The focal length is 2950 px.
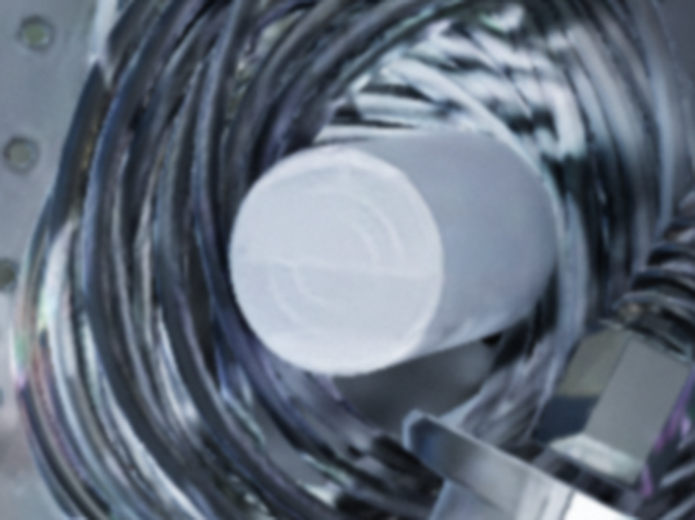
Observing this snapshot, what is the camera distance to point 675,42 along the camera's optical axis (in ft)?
2.04

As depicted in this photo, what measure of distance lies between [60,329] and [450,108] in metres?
0.09

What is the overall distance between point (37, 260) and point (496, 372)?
95 mm

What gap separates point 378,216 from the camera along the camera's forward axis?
1.764ft

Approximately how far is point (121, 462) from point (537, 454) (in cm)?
8.2

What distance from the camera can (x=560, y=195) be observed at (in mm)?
596

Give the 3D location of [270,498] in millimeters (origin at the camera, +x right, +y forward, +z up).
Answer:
(-15, 580, -47)

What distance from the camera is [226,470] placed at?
594mm

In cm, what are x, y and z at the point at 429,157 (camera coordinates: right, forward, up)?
(1.5, 55.4, 1.9)

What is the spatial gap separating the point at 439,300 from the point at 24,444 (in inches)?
4.27

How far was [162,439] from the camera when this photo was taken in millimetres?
569

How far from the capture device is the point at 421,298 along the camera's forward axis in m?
0.54

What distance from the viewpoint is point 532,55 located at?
0.59 m

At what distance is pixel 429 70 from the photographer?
0.60 meters

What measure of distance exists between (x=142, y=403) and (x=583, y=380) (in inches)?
3.54

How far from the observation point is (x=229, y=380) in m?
0.58

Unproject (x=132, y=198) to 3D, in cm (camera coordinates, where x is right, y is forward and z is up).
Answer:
(-4.2, 58.2, 1.2)

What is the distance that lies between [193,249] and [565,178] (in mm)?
78
